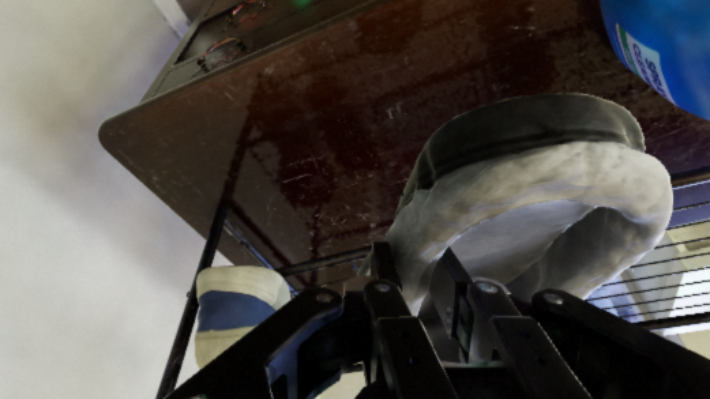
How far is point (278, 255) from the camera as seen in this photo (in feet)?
2.216

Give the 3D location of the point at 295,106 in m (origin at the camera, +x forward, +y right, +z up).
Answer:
(0.461, -0.070, 0.107)

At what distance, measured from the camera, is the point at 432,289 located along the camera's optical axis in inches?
6.59

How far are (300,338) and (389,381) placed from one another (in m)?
0.028

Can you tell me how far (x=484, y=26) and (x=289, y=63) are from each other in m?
0.200

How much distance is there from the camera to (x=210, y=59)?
1.726 feet

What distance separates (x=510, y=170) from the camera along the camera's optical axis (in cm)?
11.5

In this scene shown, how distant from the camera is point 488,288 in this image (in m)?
0.128

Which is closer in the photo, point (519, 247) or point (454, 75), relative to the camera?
point (519, 247)

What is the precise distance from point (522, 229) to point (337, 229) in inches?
18.65

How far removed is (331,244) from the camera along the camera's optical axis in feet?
2.143

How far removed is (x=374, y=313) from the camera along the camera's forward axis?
112 millimetres

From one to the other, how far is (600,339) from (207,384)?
99mm

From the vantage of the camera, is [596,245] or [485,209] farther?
[596,245]

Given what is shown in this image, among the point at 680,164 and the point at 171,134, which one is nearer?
the point at 171,134

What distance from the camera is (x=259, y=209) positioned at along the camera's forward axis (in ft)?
1.937

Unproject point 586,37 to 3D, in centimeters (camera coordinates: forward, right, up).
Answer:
(40.3, 23.0, 16.2)
